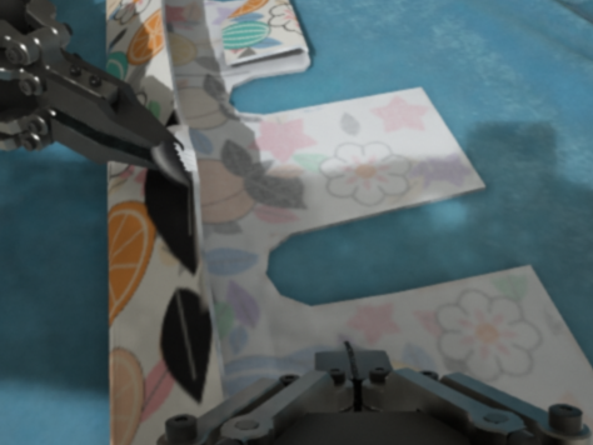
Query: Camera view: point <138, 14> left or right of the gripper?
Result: The answer is left.
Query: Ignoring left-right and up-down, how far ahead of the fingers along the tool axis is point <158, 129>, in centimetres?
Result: That'd be 1.6 centimetres.
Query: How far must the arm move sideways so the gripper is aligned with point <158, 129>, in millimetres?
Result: Maybe 78 millimetres to the left.
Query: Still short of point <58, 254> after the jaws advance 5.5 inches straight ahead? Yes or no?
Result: no
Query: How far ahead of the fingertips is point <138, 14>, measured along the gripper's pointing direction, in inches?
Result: Around 5.4 inches to go.
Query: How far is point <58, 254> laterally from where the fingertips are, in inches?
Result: Roughly 5.5 inches to the left.
